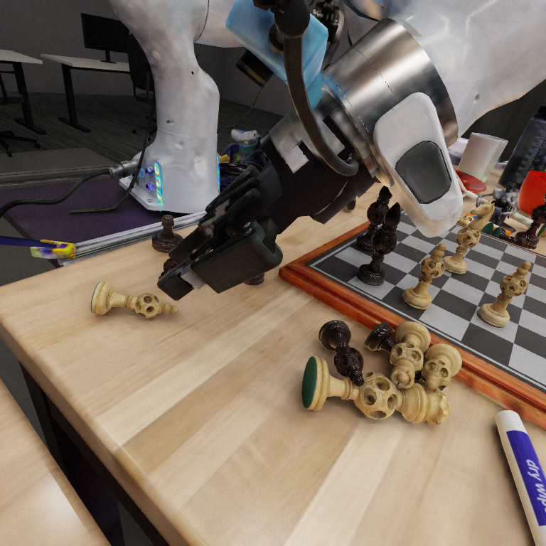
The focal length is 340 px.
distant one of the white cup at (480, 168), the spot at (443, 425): white cup at (480, 168)
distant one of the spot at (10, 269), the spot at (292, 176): spot at (10, 269)
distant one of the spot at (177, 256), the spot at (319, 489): spot at (177, 256)
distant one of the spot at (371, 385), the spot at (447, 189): spot at (371, 385)
